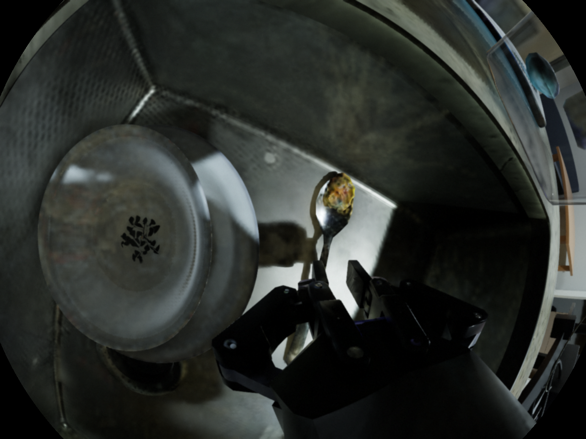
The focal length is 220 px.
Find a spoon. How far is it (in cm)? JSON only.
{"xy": [341, 191], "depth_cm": 19.7}
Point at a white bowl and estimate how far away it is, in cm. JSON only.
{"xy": [105, 229], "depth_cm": 14.4}
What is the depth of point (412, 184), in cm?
18.1
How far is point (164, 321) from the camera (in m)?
0.109
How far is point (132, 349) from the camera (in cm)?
9.3
